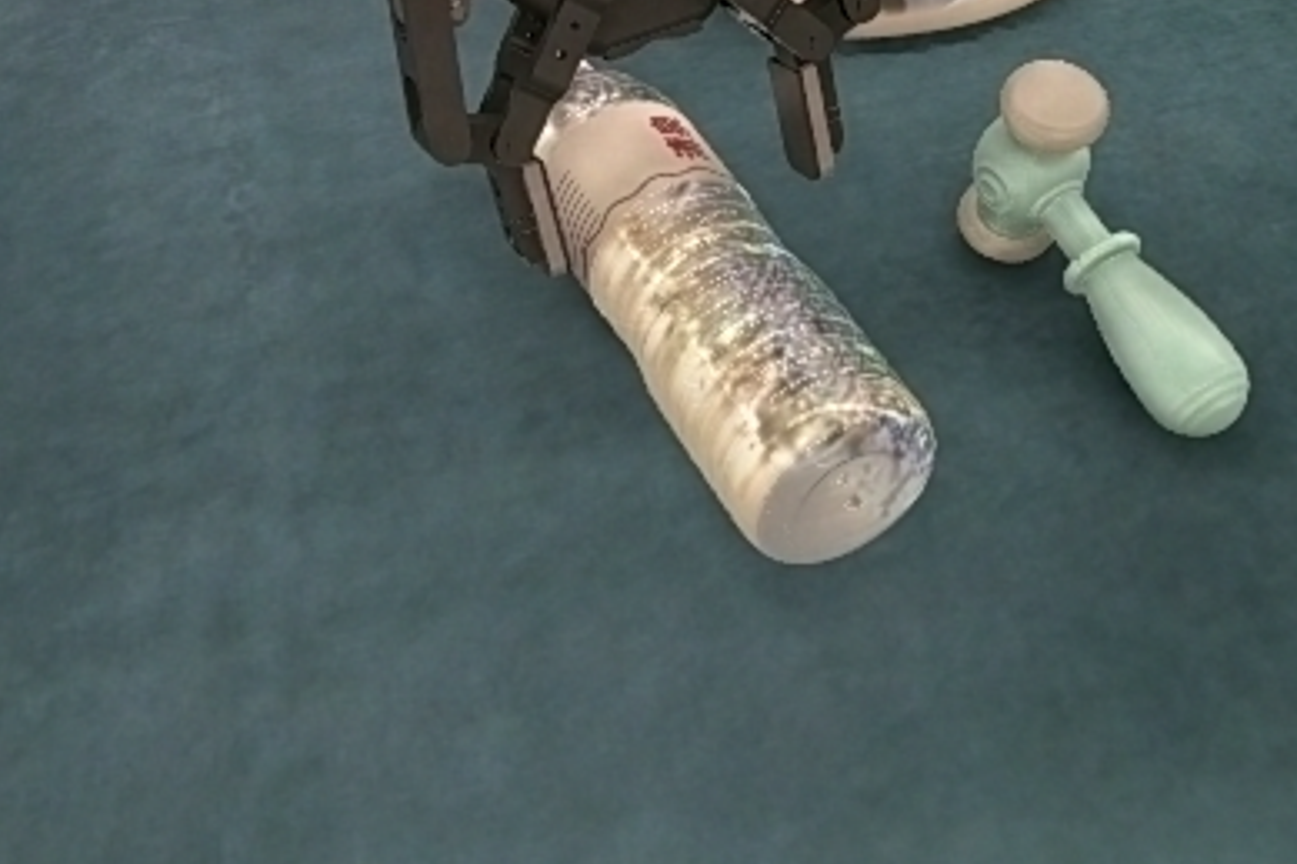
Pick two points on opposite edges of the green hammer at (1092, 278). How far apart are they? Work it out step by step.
Physical size: about 11.5 cm
Edges: (1000, 98), (1170, 430)
Size in pixels = sqrt((1170 - 1000)^2 + (430 - 98)^2) = 373 px
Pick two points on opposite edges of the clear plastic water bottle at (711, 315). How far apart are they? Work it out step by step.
Physical size: about 5.8 cm
Edges: (640, 372), (791, 253)
Size in pixels = sqrt((791 - 640)^2 + (372 - 253)^2) = 192 px
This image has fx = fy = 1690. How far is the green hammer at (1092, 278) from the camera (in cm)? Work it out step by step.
Distance = focal length * physical size / size in pixels = 1690 * 11.5 / 373 = 52.1 cm
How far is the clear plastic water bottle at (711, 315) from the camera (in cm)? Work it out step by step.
Distance = focal length * physical size / size in pixels = 1690 * 5.8 / 192 = 51.1 cm
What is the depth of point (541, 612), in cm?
49.2
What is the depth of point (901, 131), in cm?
63.4
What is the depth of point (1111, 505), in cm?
50.9
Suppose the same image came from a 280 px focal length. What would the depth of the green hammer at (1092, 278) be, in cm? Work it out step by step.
Distance = focal length * physical size / size in pixels = 280 * 11.5 / 373 = 8.6 cm
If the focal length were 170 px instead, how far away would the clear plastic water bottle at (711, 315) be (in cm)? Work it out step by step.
Distance = focal length * physical size / size in pixels = 170 * 5.8 / 192 = 5.1 cm
